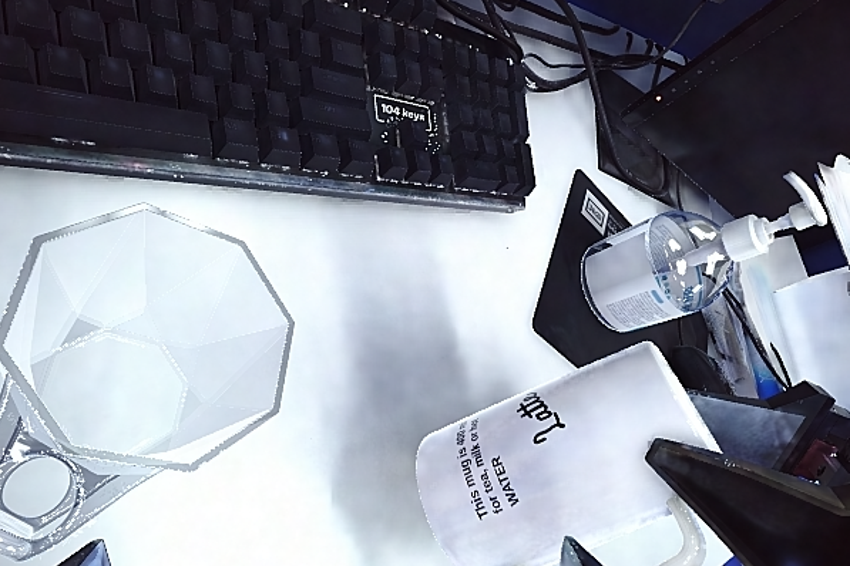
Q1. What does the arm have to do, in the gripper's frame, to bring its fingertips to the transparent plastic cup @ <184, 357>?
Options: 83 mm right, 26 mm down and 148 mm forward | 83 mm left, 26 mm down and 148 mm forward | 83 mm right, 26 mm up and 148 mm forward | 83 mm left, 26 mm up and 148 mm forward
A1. 83 mm left, 26 mm down and 148 mm forward

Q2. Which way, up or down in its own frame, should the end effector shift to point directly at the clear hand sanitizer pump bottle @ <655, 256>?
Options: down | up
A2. down

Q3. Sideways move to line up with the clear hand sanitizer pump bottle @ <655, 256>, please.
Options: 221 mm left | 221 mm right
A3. 221 mm right

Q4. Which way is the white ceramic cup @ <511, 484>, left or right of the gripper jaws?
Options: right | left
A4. right

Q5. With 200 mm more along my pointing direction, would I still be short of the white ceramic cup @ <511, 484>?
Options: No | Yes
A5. No

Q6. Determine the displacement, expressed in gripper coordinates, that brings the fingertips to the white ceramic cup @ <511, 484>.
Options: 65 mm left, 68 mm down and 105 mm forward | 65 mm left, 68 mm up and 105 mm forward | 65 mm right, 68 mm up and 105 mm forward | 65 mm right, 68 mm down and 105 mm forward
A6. 65 mm right, 68 mm down and 105 mm forward

